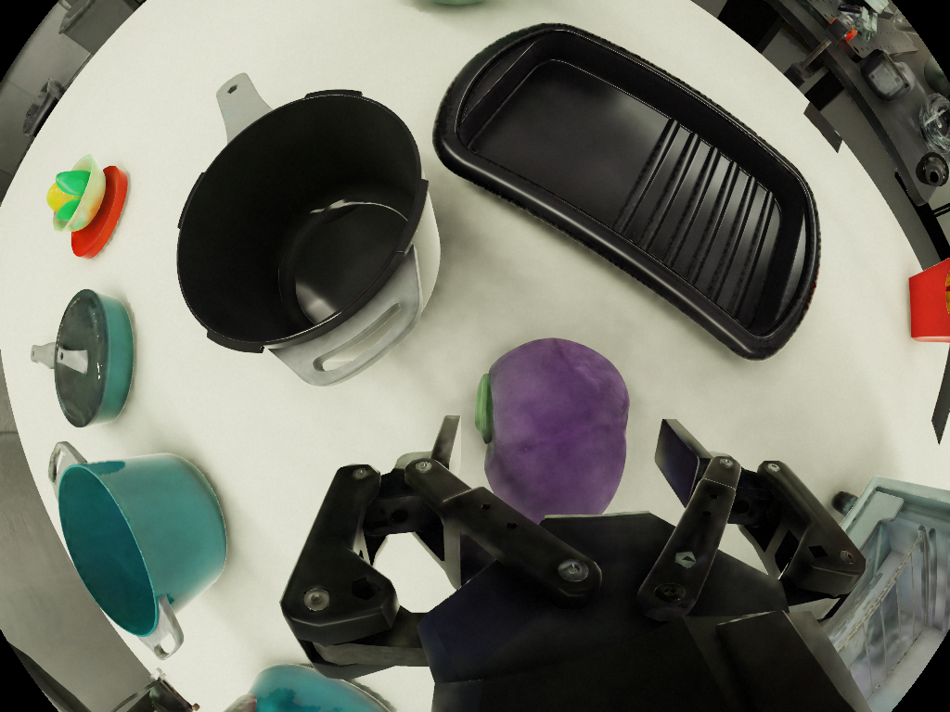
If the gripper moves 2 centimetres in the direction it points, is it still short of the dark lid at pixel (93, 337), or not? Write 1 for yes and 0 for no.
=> 0
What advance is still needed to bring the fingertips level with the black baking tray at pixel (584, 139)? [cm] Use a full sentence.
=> In the gripper's forward direction, the gap from the tips to the black baking tray at pixel (584, 139) measures 8.4 centimetres.
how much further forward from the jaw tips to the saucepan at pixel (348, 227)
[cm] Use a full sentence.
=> For the fingertips to be even with the saucepan at pixel (348, 227), the arm must advance 6.5 centimetres.
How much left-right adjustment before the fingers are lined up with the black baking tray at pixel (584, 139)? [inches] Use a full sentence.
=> I need to move sideways to line up with the black baking tray at pixel (584, 139), and the move is 1.0 inches right.
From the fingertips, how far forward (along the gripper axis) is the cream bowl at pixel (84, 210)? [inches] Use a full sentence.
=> Looking down the gripper's axis, the fingertips are behind the cream bowl at pixel (84, 210) by 2.0 inches.
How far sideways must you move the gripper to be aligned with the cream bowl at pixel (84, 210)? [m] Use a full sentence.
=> The lateral offset of the cream bowl at pixel (84, 210) from the gripper fingertips is 0.397 metres left.
